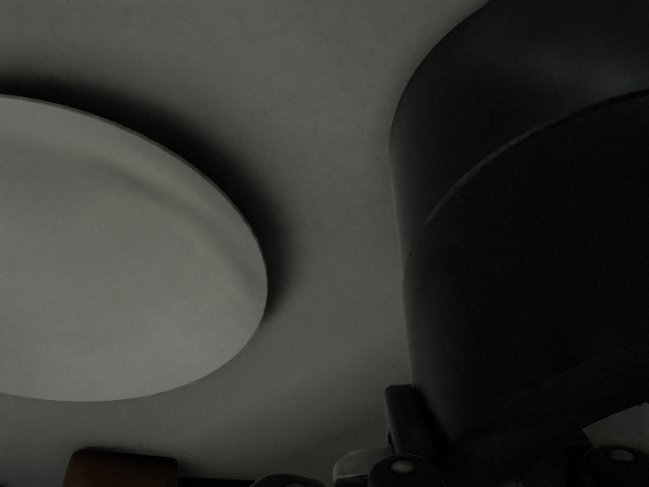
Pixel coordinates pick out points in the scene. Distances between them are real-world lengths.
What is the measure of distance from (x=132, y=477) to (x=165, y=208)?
171 millimetres

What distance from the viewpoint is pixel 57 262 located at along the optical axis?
23.7cm

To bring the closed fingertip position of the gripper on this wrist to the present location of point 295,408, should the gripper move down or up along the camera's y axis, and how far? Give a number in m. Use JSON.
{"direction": "down", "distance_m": 0.032}

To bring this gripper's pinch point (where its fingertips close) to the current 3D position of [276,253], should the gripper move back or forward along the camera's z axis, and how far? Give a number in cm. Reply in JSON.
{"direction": "forward", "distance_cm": 7.6}

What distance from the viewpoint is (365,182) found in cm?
22.1

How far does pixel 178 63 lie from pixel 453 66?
0.071 m

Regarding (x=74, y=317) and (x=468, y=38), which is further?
(x=74, y=317)

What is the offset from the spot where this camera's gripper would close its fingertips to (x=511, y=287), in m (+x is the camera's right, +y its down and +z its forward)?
(0.001, -0.033, -0.040)

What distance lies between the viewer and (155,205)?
0.712 ft

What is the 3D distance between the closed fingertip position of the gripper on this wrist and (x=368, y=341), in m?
0.117

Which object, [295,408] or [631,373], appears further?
[295,408]

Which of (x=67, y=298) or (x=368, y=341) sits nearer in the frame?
(x=67, y=298)

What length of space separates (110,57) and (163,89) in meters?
0.016

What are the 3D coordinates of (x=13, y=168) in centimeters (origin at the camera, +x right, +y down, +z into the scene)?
(-8.9, -2.1, 20.7)

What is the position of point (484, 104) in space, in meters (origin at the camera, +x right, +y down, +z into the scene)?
(0.035, -0.030, 0.157)

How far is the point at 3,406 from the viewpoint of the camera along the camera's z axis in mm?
312

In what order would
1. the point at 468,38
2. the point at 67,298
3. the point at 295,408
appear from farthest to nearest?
1. the point at 295,408
2. the point at 67,298
3. the point at 468,38

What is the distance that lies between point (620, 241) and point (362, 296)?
150 mm

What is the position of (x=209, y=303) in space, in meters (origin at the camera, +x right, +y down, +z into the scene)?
(-0.039, 0.021, 0.248)

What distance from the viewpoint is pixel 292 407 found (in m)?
0.319

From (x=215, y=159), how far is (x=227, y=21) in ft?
0.149

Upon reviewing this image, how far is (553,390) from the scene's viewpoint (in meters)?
0.115

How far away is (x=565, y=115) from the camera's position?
0.463 feet

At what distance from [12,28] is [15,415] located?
198mm

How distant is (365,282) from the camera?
0.257 meters

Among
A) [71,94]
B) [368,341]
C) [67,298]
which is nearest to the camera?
[71,94]

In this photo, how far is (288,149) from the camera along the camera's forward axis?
0.210 meters
